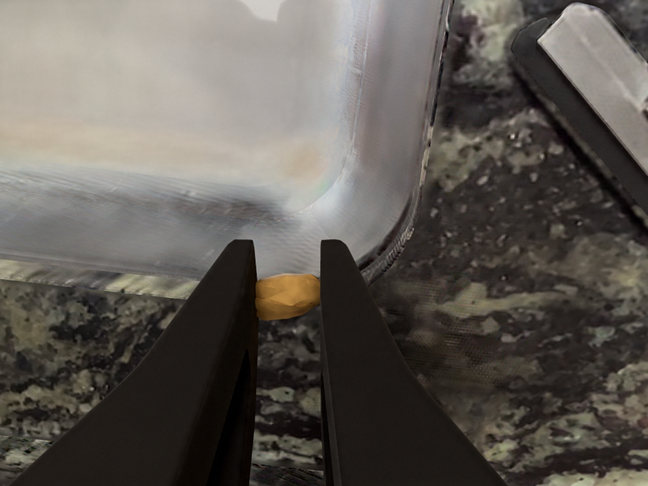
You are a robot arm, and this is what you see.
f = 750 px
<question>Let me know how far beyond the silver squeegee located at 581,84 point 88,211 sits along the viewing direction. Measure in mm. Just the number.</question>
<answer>115</answer>
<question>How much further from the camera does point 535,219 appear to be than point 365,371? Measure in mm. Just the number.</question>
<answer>284</answer>
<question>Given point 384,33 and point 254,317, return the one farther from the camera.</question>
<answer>point 384,33</answer>
